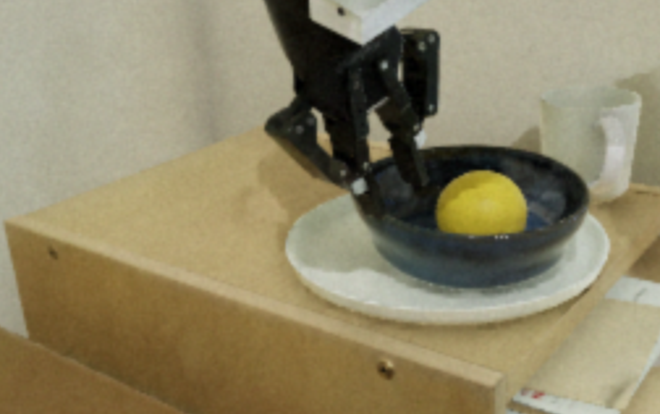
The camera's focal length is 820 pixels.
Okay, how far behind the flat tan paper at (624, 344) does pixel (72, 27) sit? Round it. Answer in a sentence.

Pixel (72, 27) is farther from the camera than the flat tan paper at (624, 344) by 48 cm.

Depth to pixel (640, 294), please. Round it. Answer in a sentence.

The distance from the camera to pixel (640, 294) is 67 cm.

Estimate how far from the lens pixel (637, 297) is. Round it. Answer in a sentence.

The distance between the camera and pixel (637, 297) comes out to 67 cm.

